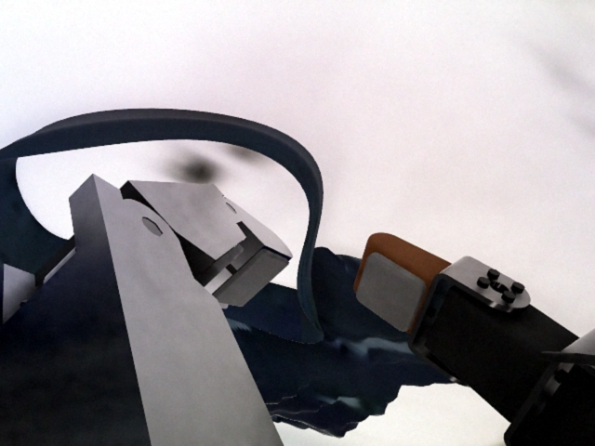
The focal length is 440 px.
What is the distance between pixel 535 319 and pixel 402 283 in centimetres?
4.2

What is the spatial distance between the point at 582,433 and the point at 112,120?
0.593ft

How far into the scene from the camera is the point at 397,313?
0.16 m

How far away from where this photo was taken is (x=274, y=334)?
0.775 ft

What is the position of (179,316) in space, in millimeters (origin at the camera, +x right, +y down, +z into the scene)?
(-18, 14, 67)

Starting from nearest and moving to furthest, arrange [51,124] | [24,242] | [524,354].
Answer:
1. [524,354]
2. [51,124]
3. [24,242]

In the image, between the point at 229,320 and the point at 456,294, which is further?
the point at 229,320

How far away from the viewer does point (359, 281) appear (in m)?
0.17

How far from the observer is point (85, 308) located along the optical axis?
0.06 meters

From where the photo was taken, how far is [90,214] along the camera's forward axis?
73mm

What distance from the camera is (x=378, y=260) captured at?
16.1 cm

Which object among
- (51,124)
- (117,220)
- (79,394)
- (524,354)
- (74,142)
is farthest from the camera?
(51,124)

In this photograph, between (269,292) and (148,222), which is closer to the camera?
(148,222)

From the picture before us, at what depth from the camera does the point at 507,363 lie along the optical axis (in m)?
0.14

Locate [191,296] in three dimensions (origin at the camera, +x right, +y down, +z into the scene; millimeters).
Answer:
(-18, 12, 75)

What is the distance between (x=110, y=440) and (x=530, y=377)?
4.84 inches

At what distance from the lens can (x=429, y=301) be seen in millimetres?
153

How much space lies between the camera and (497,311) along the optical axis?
140 millimetres

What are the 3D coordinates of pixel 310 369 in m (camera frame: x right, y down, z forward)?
(0.007, 0.080, 0.244)

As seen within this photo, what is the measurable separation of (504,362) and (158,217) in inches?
4.40

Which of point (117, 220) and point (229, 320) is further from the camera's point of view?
point (229, 320)

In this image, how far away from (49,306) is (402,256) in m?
0.12
